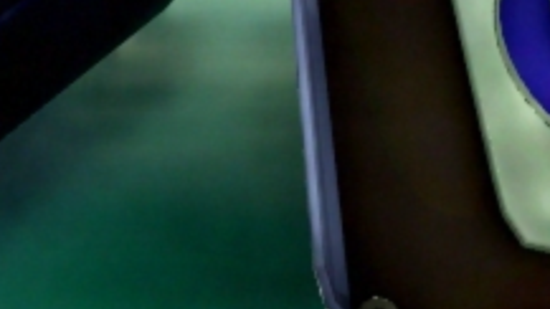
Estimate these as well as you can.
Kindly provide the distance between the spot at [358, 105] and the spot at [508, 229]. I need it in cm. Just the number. 4.4
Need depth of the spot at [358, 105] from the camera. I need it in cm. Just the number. 14.7
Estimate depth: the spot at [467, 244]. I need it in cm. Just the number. 12.6
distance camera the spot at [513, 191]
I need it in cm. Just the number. 12.5
